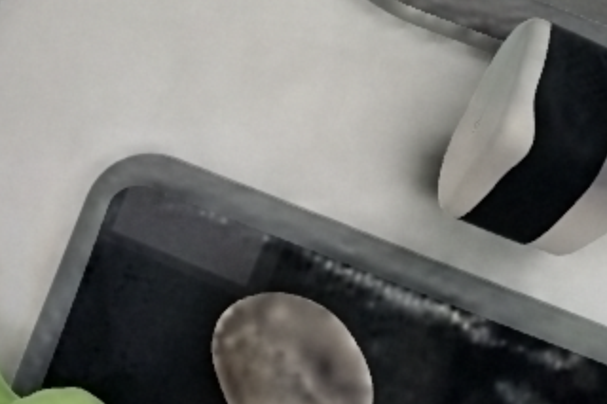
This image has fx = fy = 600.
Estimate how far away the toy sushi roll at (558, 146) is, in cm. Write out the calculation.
Physical size ≈ 3.8 cm
Edge pixels: (516, 242), (603, 45)
Size in the image = √((603 − 516)² + (242 − 45)²) = 215 px
Distance = focal length × physical size / size in the image = 600 × 3.8 / 215 = 10.6 cm
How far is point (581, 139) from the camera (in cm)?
10.1
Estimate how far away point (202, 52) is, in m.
0.136
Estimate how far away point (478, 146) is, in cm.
10.8
